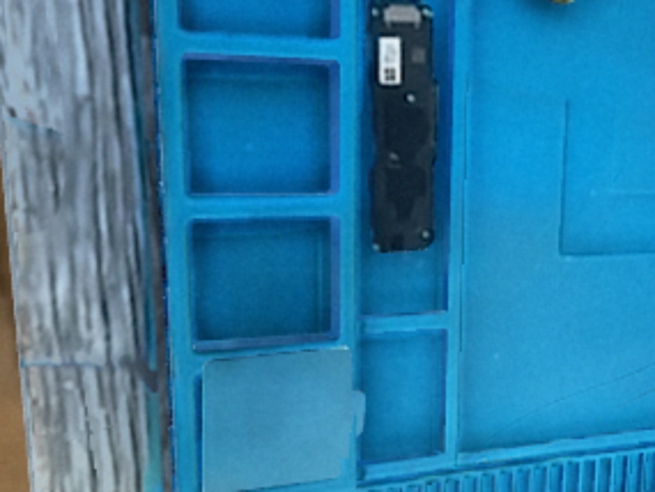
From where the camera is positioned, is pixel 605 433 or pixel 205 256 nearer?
pixel 205 256

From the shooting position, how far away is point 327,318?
0.664ft

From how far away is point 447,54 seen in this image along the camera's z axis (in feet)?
0.669

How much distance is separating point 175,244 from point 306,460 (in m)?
0.072

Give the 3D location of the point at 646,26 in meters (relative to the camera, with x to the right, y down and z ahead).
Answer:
(0.102, -0.070, 0.222)

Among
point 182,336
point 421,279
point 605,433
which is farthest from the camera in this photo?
point 605,433

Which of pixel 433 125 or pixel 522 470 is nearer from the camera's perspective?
pixel 433 125

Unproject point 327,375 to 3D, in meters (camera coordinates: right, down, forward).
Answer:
(0.000, 0.037, 0.192)

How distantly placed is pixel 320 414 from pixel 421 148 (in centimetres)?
8.1

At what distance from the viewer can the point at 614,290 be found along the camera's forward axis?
0.749ft

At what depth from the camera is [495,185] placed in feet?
0.697

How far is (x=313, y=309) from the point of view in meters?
0.201

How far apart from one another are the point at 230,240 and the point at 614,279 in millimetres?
128

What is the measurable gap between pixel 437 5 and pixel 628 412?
0.151 meters

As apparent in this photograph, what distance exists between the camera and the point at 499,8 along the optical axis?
0.678ft

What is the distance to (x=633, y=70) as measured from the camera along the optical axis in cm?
22.2

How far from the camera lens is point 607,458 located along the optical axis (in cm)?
23.5
